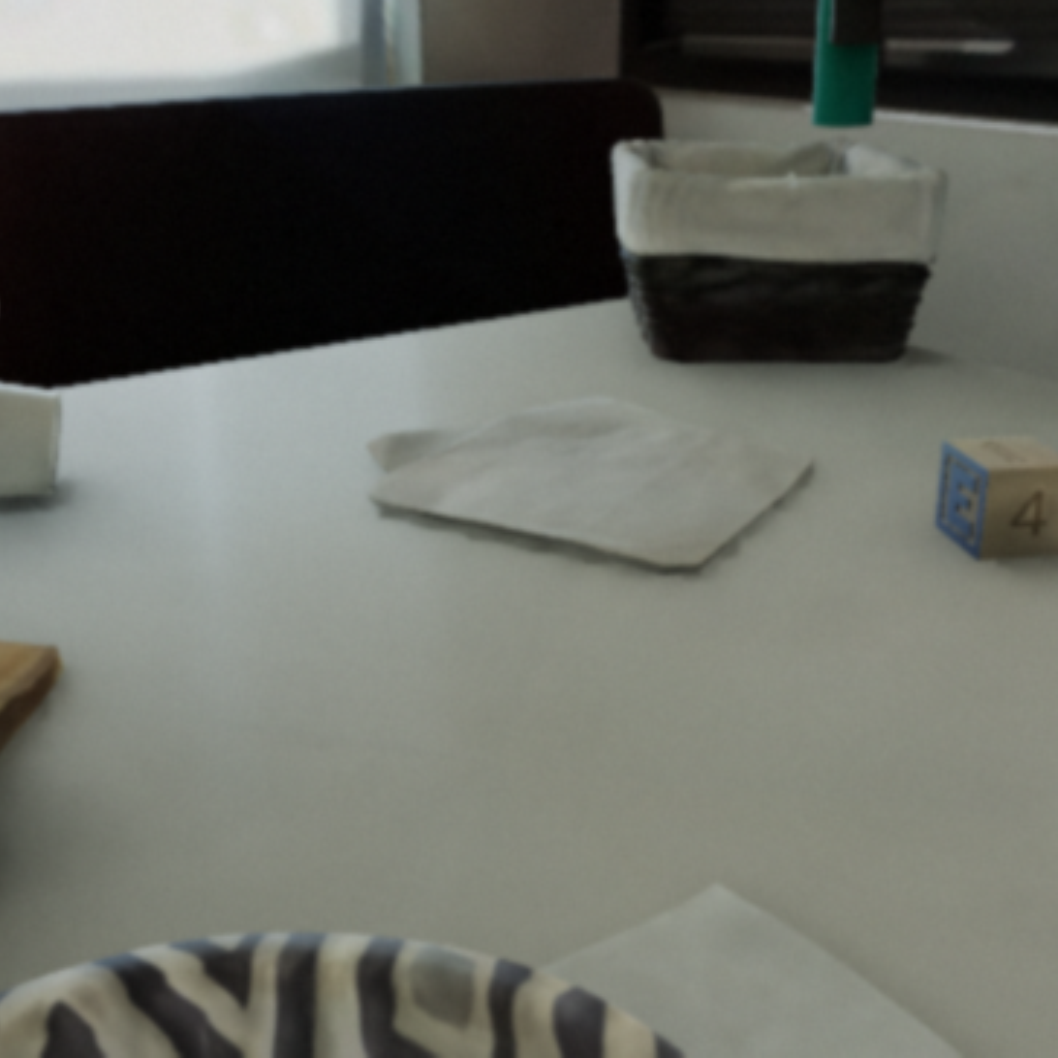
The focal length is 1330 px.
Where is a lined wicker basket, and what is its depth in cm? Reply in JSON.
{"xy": [751, 248], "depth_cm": 60.1}
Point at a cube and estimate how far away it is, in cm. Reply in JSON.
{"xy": [1018, 507], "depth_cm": 40.1}
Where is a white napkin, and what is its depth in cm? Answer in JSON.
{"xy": [556, 478], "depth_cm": 46.9}
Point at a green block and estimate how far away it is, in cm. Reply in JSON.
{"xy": [853, 100], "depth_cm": 62.7}
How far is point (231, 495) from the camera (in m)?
0.475
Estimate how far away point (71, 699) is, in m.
0.336
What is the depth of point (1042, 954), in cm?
23.9
